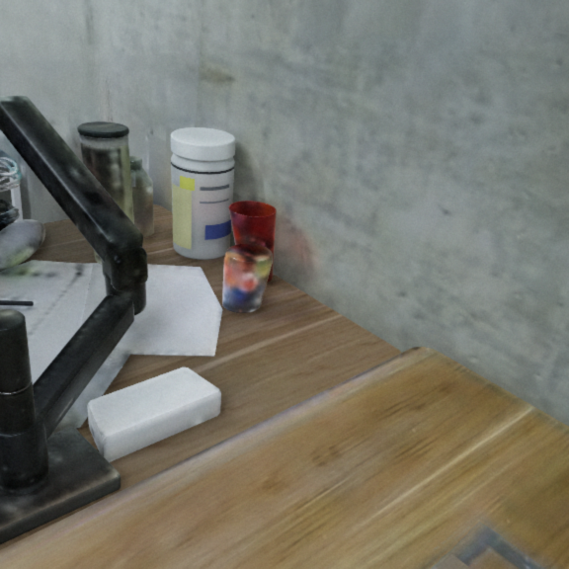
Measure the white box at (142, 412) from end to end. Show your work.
Physical span ≈ 14.4 cm
Edge pixels: (91, 435), (211, 383)
Apparent span = √((211 - 91)² + (435 - 383)²) = 131 px
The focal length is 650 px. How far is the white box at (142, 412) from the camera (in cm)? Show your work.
Distance = focal length × physical span / apparent span = 650 × 14.4 / 131 = 71.5 cm
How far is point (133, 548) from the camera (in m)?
0.555
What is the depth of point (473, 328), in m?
0.866
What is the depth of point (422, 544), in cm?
59.6
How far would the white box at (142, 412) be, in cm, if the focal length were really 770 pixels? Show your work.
Distance = focal length × physical span / apparent span = 770 × 14.4 / 131 = 84.6 cm
